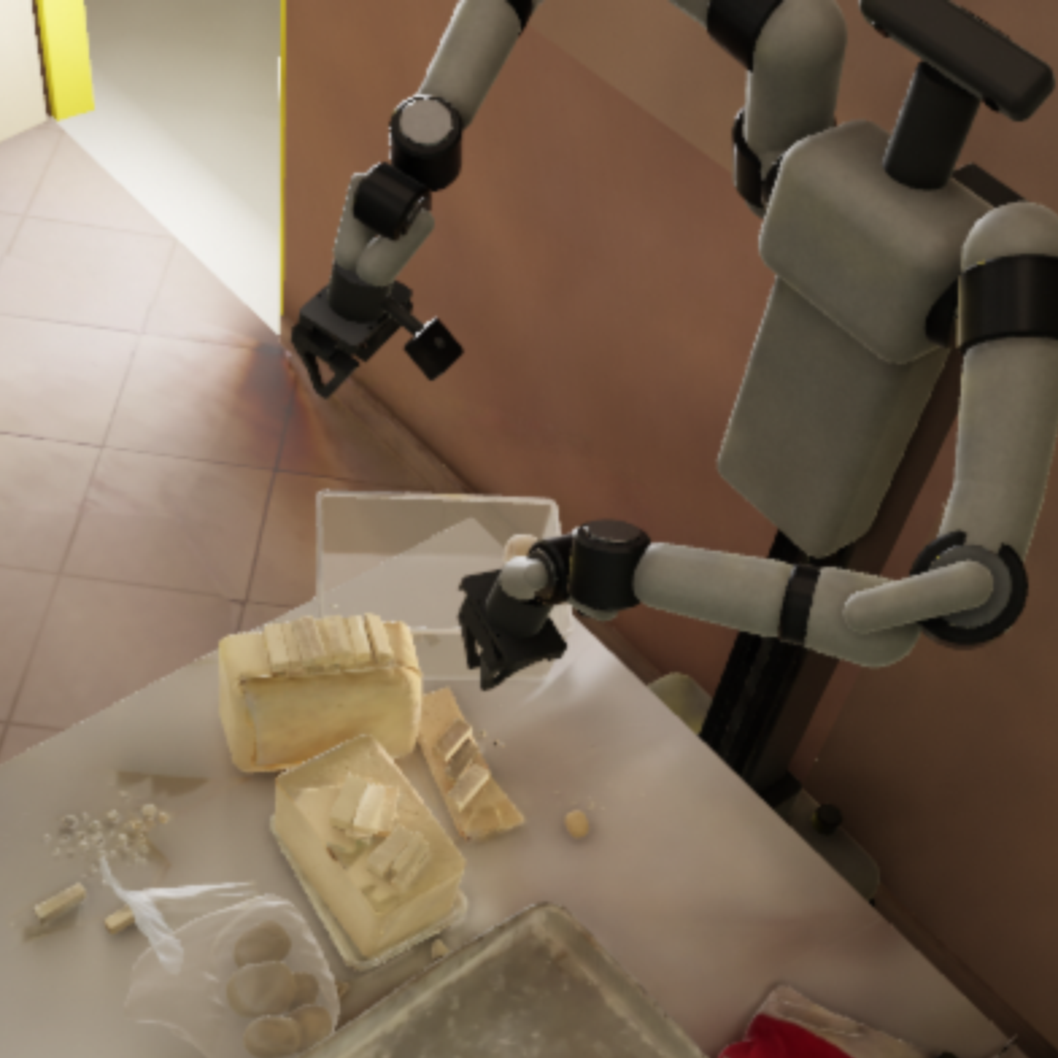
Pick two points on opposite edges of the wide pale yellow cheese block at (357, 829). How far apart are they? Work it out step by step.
Actual span ≈ 19.2 cm
Edge pixels: (309, 761), (428, 928)
Apparent span = √((428 - 309)² + (928 - 761)²) = 205 px
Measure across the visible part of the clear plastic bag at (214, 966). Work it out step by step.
Actual span ≈ 15.7 cm
Edge pixels: (200, 1049), (229, 882)
Apparent span = √((229 - 200)² + (1049 - 882)²) = 169 px
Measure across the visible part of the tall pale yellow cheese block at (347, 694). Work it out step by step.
Actual span ≈ 20.1 cm
Edge pixels: (219, 705), (420, 689)
Apparent span = √((420 - 219)² + (705 - 689)²) = 202 px
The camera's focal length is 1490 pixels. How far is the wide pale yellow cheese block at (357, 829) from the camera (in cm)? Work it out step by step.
Distance = focal length × actual span / apparent span = 1490 × 19.2 / 205 = 139.6 cm
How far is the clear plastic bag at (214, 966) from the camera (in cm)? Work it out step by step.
Distance = focal length × actual span / apparent span = 1490 × 15.7 / 169 = 138.4 cm
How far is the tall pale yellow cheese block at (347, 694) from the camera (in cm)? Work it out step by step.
Distance = focal length × actual span / apparent span = 1490 × 20.1 / 202 = 148.3 cm
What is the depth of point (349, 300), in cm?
136.5
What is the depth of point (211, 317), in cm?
305.1
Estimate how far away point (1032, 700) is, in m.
1.925
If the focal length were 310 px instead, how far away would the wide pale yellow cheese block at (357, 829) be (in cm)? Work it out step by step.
Distance = focal length × actual span / apparent span = 310 × 19.2 / 205 = 29.0 cm
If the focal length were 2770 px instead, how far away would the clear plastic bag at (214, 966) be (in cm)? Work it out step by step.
Distance = focal length × actual span / apparent span = 2770 × 15.7 / 169 = 257.3 cm
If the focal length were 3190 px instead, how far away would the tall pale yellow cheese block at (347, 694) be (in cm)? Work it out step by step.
Distance = focal length × actual span / apparent span = 3190 × 20.1 / 202 = 317.4 cm
